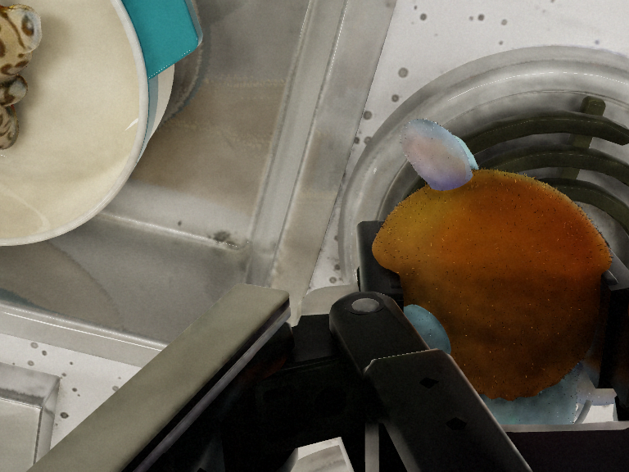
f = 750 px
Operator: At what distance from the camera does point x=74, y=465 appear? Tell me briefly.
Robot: Somewhere near 0.085 meters.
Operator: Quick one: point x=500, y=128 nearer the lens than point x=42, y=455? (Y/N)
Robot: Y.
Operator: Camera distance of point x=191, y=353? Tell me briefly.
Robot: It's 0.106 meters away.
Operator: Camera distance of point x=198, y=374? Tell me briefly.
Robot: Roughly 0.101 meters from the viewpoint.
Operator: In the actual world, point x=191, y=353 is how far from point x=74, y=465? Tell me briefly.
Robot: Just about 0.025 meters.
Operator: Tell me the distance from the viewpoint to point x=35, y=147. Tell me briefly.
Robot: Looks like 0.322 meters.
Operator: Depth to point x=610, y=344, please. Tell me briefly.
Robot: Maybe 0.136 meters.
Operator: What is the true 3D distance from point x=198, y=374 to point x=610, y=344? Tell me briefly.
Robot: About 0.078 meters apart.
